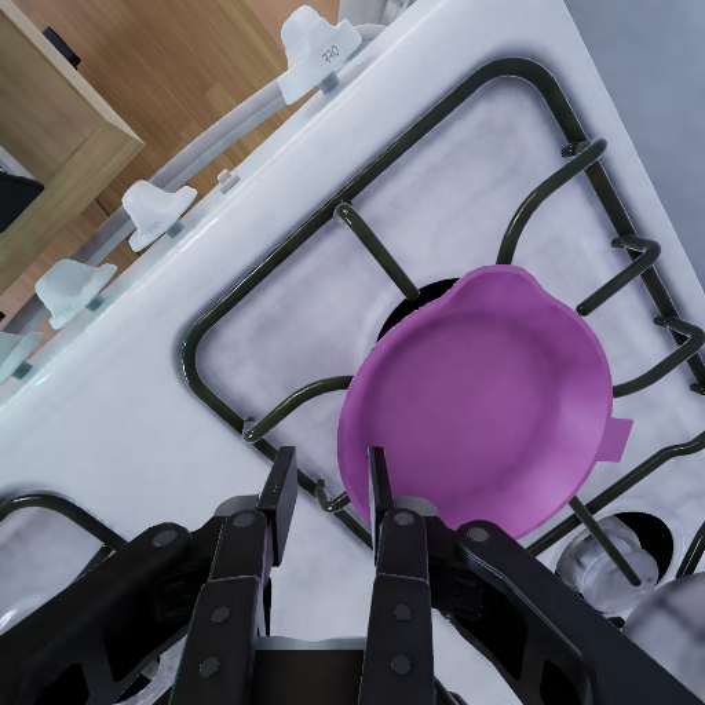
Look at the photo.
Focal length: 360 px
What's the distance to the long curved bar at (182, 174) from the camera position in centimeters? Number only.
30.1
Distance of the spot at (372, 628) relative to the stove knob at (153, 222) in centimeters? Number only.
21.8
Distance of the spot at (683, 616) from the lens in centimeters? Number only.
19.1
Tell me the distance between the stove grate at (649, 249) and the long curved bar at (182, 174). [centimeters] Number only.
32.6
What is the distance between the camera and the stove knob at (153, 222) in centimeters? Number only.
20.3
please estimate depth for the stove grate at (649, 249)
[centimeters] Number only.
17.2
